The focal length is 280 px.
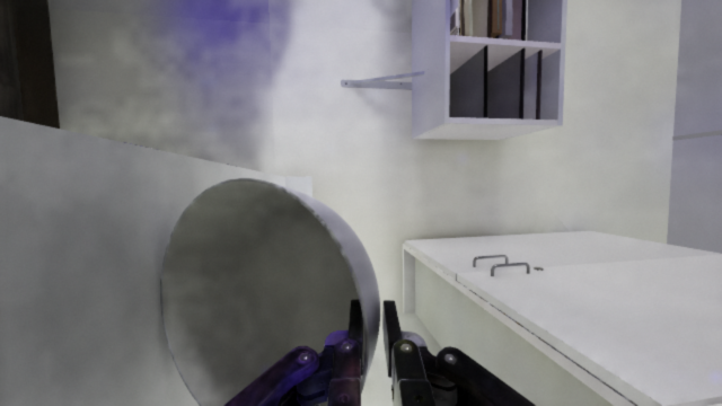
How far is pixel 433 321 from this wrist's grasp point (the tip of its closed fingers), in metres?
0.960

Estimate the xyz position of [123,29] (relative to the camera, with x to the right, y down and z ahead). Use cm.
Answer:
(-84.0, -61.2, 99.2)

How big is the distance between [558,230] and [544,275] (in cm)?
77.5

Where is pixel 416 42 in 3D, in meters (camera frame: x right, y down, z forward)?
(0.218, -0.628, 1.096)

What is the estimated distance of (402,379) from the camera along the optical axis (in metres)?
0.107

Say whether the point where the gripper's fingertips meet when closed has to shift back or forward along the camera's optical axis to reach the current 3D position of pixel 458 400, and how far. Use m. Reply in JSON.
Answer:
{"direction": "back", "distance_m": 0.048}

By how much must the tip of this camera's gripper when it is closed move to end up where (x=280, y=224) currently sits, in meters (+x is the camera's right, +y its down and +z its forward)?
(-0.076, -0.050, 0.065)

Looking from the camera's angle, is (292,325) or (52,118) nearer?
(292,325)

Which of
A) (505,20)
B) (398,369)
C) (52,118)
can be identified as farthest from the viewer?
(52,118)

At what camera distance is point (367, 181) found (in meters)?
1.165

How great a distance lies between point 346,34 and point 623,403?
1251 millimetres

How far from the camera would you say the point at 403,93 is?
45.80 inches

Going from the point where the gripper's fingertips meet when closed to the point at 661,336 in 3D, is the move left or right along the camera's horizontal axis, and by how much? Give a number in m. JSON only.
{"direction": "right", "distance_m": 0.453}

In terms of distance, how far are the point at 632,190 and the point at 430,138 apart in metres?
1.080

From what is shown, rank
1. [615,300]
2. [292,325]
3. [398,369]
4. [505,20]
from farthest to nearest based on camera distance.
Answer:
[505,20], [615,300], [292,325], [398,369]

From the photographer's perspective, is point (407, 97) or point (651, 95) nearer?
point (407, 97)

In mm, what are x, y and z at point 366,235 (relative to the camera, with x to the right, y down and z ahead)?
(21, 135, 1180)

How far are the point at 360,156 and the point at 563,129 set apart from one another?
956 mm

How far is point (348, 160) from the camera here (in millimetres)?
1147

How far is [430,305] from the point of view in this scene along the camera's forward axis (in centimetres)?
105.0

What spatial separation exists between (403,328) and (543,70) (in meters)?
1.077

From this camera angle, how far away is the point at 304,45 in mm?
1090

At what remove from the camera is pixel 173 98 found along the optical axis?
1.031 metres

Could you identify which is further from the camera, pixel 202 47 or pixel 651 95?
pixel 651 95

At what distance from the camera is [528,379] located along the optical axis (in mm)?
561

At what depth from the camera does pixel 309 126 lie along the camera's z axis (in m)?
1.114

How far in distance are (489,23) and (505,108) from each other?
0.930ft
